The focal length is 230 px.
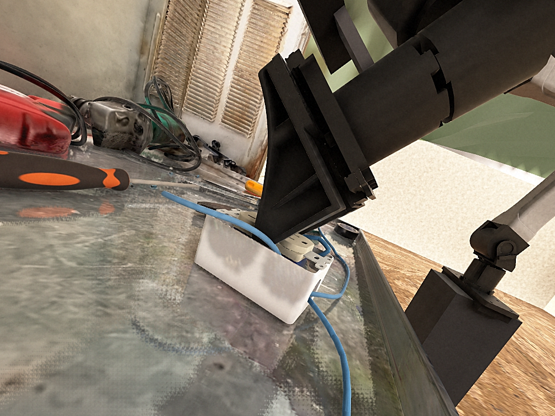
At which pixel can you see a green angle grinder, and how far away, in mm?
(124,115), 459 mm

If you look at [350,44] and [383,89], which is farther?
[350,44]

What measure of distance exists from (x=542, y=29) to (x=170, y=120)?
627 millimetres

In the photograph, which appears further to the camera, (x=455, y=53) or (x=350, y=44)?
(x=350, y=44)

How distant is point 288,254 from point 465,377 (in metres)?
0.584

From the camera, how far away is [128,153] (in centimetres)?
48.9

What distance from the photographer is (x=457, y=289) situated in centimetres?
44.0

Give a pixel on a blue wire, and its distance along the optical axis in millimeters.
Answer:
[187,204], 159 millimeters

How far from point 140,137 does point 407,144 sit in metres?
0.488

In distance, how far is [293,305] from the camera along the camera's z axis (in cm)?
15.8

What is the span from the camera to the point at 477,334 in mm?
406

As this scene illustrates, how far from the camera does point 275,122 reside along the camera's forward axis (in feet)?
0.515

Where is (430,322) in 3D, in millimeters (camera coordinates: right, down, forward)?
(345, 257, 447)

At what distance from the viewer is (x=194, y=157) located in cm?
58.3

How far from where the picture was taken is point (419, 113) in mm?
130

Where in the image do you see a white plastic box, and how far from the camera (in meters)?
[248, 274], 0.175 meters

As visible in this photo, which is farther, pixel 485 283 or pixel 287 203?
pixel 485 283

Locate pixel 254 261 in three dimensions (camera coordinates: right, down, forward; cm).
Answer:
(-1.6, 4.2, 17.2)

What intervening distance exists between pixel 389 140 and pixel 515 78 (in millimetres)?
70

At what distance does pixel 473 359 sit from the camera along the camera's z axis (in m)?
0.412
